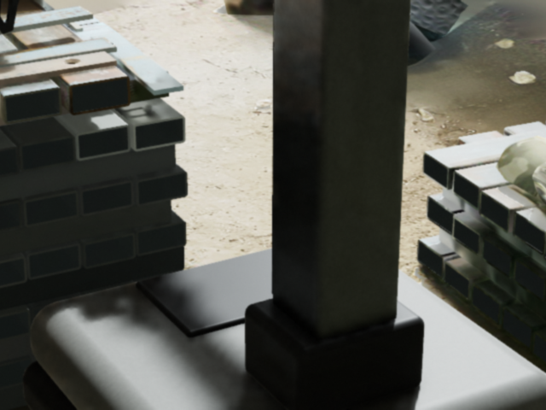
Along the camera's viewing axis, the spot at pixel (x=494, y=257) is 2.14 meters out.
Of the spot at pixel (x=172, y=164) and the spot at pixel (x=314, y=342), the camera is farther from the spot at pixel (x=172, y=164).
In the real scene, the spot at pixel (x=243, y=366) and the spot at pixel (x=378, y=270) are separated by 0.21 meters, point to point.
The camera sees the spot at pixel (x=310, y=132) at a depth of 1.49 meters.
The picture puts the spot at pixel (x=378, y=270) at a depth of 1.57 meters.
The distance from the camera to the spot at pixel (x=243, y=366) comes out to 1.68 meters.
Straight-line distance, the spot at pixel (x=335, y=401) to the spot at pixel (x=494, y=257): 0.62 meters.
